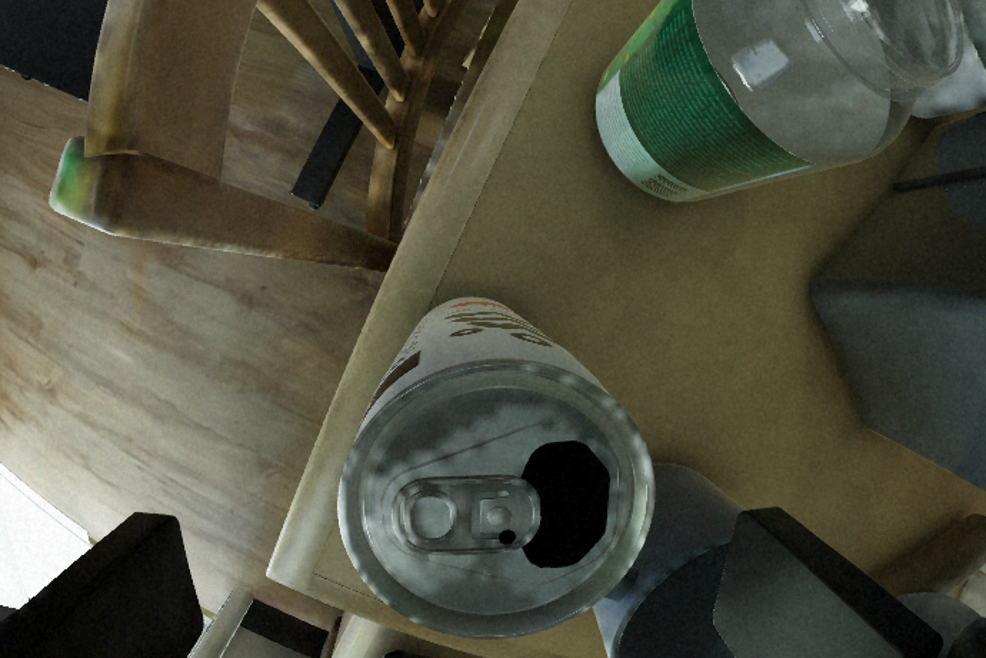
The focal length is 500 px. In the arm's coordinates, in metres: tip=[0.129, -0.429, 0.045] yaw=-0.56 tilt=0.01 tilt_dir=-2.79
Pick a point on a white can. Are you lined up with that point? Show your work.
White can: pixel (509, 515)
Spot straight below the gripper: (458, 530)
Offset right in the image ≈ 0.009 m
Offset up in the image ≈ 0.003 m
Image right, in the arm's axes = (cos(yaw), sin(yaw)) = (cos(-0.56), sin(-0.56)) = (0.847, -0.531)
Image up, in the arm's axes = (-sin(yaw), cos(yaw)) = (0.531, 0.847)
Move = offset right × image right + offset up × image up = 0.009 × (0.847, -0.531) + 0.003 × (0.531, 0.847) = (0.009, -0.002) m
Goal = tip + move = (0.129, -0.429) + (0.009, -0.002) = (0.138, -0.431) m
Distance to move = √(0.009² + (-0.002)²) = 0.009 m
Lined up (within 0.02 m)? 0.009 < 0.02, so yes
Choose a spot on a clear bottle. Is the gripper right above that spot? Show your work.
Clear bottle: pixel (759, 55)
Spot straight below the gripper: (458, 530)
Offset right in the image ≈ 0.073 m
Offset up in the image ≈ 0.098 m
Image right, in the arm's axes = (cos(yaw), sin(yaw)) = (cos(-0.56), sin(-0.56)) = (0.847, -0.531)
Image up, in the arm's axes = (-sin(yaw), cos(yaw)) = (0.531, 0.847)
Move = offset right × image right + offset up × image up = 0.073 × (0.847, -0.531) + 0.098 × (0.531, 0.847) = (0.114, 0.044) m
Goal = tip + move = (0.129, -0.429) + (0.114, 0.044) = (0.243, -0.385) m
Distance to move = √(0.114² + 0.044²) = 0.122 m
Lined up (within 0.02 m)? 0.122 ≥ 0.02, so no
